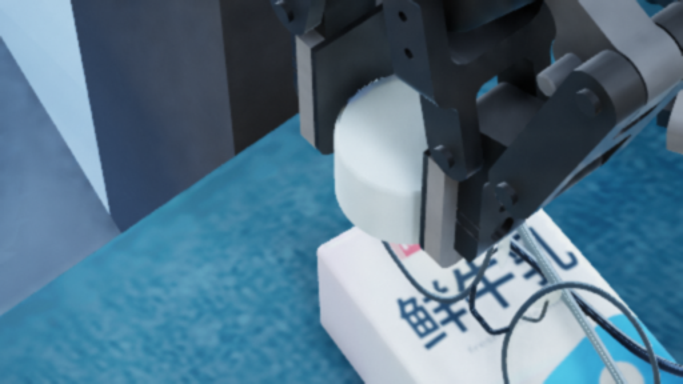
When the spot at (194, 204) and the spot at (298, 19) are compared by camera distance, the farther is the spot at (194, 204).
The Euclidean distance from the spot at (298, 19) to the spot at (194, 204) measures 24 cm.
The spot at (91, 154) and the spot at (130, 110) sit about 23 cm from each other.
From the spot at (475, 370) to the spot at (403, 234) it is 13 cm.
